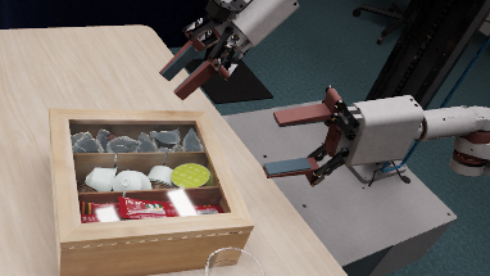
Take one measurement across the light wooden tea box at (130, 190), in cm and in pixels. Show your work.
Actual size: about 23.1 cm
Edge pixels: (52, 197), (235, 183)
Size in pixels = sqrt((235 - 52)^2 + (197 - 183)^2) = 184 px
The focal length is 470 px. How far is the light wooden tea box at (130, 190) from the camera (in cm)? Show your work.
Distance = focal length * actual size / size in pixels = 470 * 23.1 / 184 = 59.0 cm
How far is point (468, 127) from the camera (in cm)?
63.0
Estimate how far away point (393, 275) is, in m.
1.634
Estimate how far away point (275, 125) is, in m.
1.406
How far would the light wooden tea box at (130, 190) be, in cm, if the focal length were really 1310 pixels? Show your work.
Distance = focal length * actual size / size in pixels = 1310 * 23.1 / 184 = 164.5 cm
